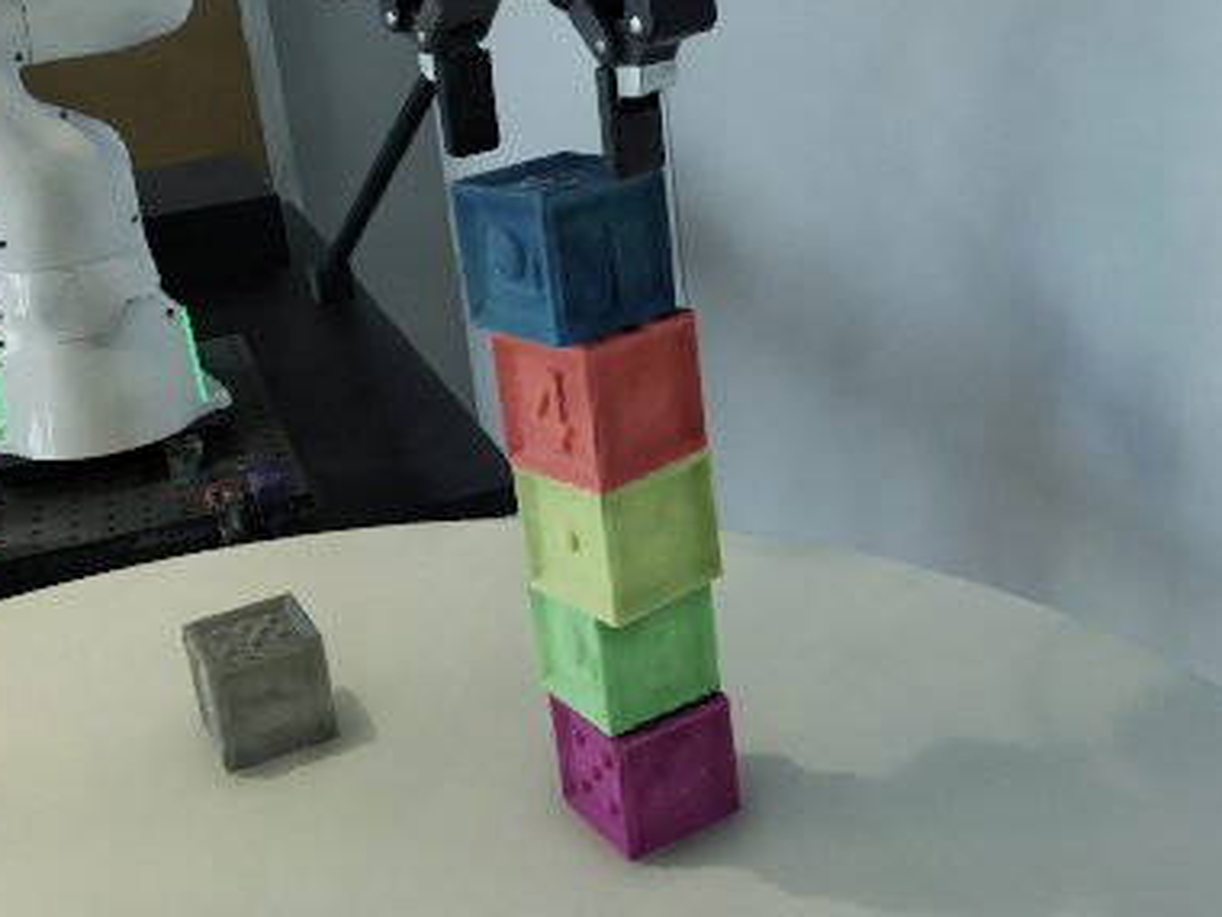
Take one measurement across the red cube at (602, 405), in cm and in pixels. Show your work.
Real size: about 7.4 cm
Edge pixels: (501, 419), (700, 392)
Size in the image = sqrt((700 - 501)^2 + (419 - 392)^2) = 201 px
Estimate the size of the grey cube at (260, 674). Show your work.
Real size: about 7.5 cm
Edge pixels: (238, 608), (287, 755)
Size in the image = sqrt((287 - 238)^2 + (755 - 608)^2) = 155 px
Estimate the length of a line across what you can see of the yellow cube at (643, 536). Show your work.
Real size: about 7.4 cm
Edge pixels: (524, 549), (716, 529)
Size in the image = sqrt((716 - 524)^2 + (549 - 529)^2) = 193 px
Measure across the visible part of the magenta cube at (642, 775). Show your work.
Real size: about 7.4 cm
Edge pixels: (559, 777), (736, 774)
Size in the image = sqrt((736 - 559)^2 + (777 - 774)^2) = 177 px
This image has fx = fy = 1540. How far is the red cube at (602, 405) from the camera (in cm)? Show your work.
Depth = focal length * real size / size in the image = 1540 * 7.4 / 201 = 56.7 cm
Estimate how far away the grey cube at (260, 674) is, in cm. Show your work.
Depth = focal length * real size / size in the image = 1540 * 7.5 / 155 = 74.5 cm
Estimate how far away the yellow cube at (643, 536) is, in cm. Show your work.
Depth = focal length * real size / size in the image = 1540 * 7.4 / 193 = 59.0 cm
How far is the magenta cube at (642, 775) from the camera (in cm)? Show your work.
Depth = focal length * real size / size in the image = 1540 * 7.4 / 177 = 64.4 cm
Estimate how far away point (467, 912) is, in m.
0.585
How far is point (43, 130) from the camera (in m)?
1.071
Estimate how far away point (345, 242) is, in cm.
159.2
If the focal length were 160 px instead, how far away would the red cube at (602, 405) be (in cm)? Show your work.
Depth = focal length * real size / size in the image = 160 * 7.4 / 201 = 5.9 cm
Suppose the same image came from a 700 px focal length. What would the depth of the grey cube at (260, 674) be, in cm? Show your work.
Depth = focal length * real size / size in the image = 700 * 7.5 / 155 = 33.9 cm
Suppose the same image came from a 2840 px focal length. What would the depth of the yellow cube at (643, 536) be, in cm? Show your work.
Depth = focal length * real size / size in the image = 2840 * 7.4 / 193 = 108.9 cm
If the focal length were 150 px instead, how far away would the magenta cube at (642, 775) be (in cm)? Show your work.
Depth = focal length * real size / size in the image = 150 * 7.4 / 177 = 6.3 cm
